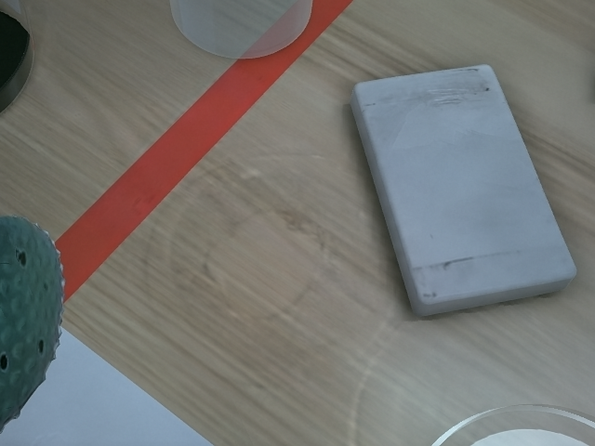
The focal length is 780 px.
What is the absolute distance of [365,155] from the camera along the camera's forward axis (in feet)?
1.057

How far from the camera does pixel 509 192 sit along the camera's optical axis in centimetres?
30.2

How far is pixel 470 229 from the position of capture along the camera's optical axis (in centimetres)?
29.4

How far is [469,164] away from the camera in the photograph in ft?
1.008

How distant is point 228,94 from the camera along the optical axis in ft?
1.092

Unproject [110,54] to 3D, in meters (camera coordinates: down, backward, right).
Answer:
(-0.074, -0.339, -0.082)

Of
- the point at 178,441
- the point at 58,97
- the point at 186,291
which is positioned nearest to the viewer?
the point at 178,441

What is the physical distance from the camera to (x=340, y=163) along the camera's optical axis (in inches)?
12.58

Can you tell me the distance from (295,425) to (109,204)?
112mm

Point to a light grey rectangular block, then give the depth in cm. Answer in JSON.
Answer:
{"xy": [426, 124], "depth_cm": 31.5}

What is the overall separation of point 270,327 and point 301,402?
0.098ft

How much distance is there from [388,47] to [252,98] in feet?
0.221

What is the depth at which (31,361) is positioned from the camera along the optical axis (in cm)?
10.3

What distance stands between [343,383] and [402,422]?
0.080 ft

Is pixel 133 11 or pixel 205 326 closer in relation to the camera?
pixel 205 326

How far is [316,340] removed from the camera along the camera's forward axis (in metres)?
0.284

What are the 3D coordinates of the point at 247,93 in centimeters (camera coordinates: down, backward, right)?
(-5.6, -33.3, -2.1)

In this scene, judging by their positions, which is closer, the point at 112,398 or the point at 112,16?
the point at 112,398
